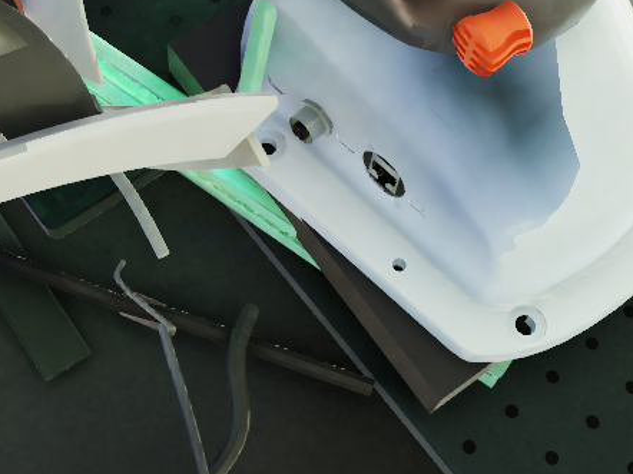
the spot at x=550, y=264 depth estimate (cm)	39.7
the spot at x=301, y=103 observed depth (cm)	41.3
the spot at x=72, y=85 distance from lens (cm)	26.7
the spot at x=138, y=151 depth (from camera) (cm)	29.0
